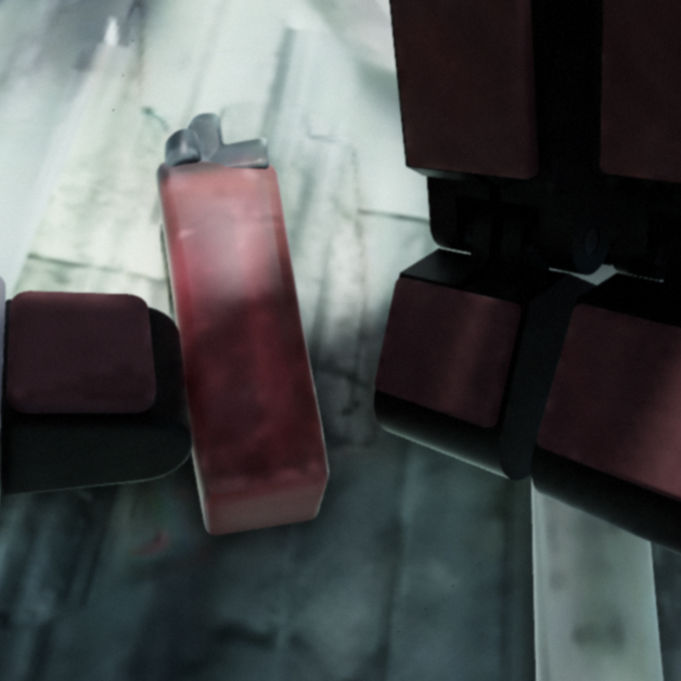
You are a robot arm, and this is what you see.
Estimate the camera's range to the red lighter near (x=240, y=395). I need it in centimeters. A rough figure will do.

That's 16 cm.

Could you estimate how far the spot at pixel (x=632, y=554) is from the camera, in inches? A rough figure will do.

Roughly 6 in from the viewpoint.

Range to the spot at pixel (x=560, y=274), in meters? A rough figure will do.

I'd estimate 0.14 m.

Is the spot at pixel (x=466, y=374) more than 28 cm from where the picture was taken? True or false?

False

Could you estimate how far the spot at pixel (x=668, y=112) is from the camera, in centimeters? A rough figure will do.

12 cm from the camera.

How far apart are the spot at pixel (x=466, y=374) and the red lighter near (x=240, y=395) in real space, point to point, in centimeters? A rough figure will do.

Roughly 4 cm in a straight line.

